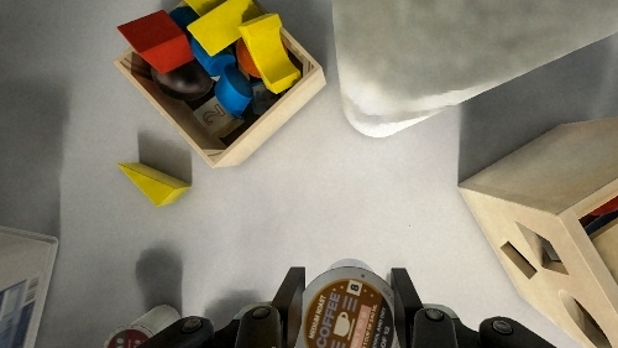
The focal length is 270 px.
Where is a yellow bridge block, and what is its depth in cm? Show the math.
Location: (271, 48)
Edge pixels: (253, 61), (284, 47)
Span in the image = sqrt((284 - 253)**2 + (61 - 47)**2) = 34 px
Physical span ~ 3.1 cm
Distance = focal length * physical span / span in the image = 270 * 3.1 / 34 = 24.6 cm
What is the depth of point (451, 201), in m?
0.298
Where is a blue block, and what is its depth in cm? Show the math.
Location: (239, 88)
Edge pixels: (222, 106), (243, 74)
Span in the image = sqrt((243 - 222)**2 + (106 - 74)**2) = 38 px
Physical span ~ 3.7 cm
Distance = focal length * physical span / span in the image = 270 * 3.7 / 38 = 26.3 cm
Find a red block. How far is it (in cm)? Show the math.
Location: (172, 51)
Edge pixels: (140, 55), (176, 24)
Span in the image = sqrt((176 - 140)**2 + (55 - 24)**2) = 48 px
Physical span ~ 3.9 cm
Distance = focal length * physical span / span in the image = 270 * 3.9 / 48 = 21.9 cm
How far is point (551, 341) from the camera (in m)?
0.292
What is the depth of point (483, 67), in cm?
6.9
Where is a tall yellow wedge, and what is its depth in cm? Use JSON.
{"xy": [146, 180], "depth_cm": 26.5}
